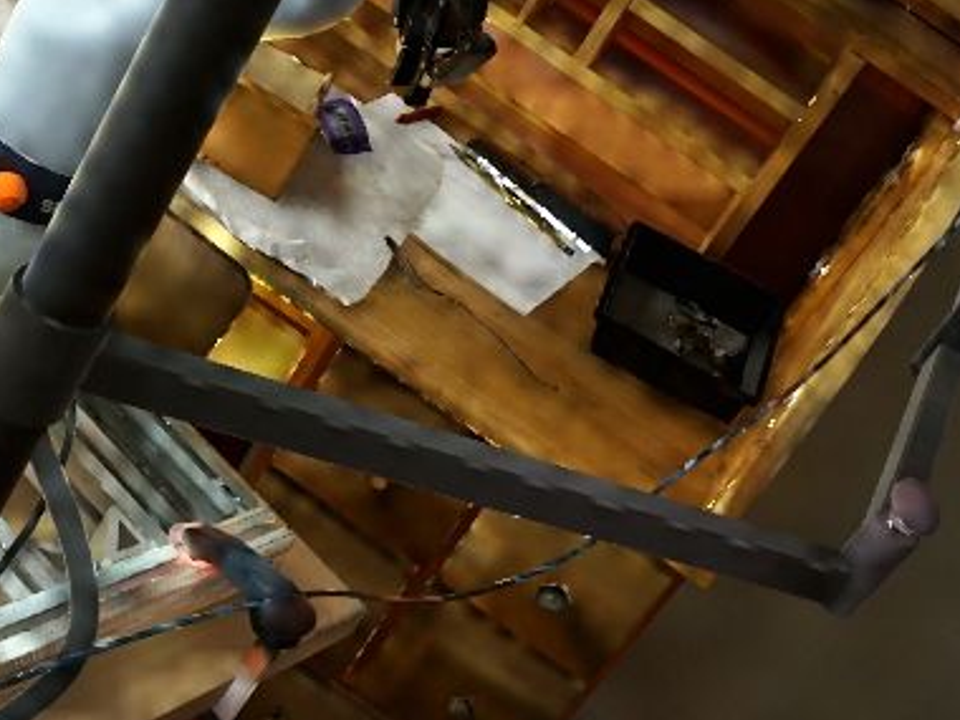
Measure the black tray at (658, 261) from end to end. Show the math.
True size ~ 17.4 cm
Endpoints: (603, 283), (770, 366)
Size in pixels = sqrt((770 - 603)**2 + (366 - 283)**2) = 186 px
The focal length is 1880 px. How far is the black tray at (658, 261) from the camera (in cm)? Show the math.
Depth = focal length * true size / size in pixels = 1880 * 17.4 / 186 = 175.9 cm
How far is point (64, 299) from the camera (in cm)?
69.1
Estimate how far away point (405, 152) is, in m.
1.848
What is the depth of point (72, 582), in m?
1.101
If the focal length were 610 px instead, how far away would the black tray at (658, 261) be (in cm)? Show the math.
Depth = focal length * true size / size in pixels = 610 * 17.4 / 186 = 57.1 cm
